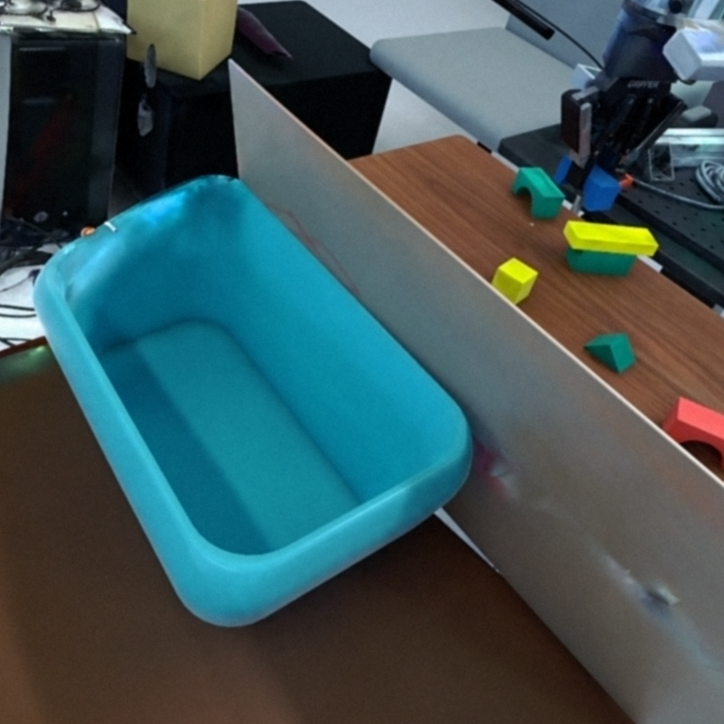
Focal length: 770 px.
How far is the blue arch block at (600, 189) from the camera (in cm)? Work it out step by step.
True span ≈ 4.3 cm
Edge pixels: (589, 211), (608, 174)
Span in the image = √((608 - 589)² + (211 - 174)²) = 42 px
Depth = focal length × true span / span in the image = 770 × 4.3 / 42 = 78.8 cm
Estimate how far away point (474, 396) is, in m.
0.566
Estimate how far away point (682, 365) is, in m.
0.713
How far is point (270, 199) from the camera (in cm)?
72.8
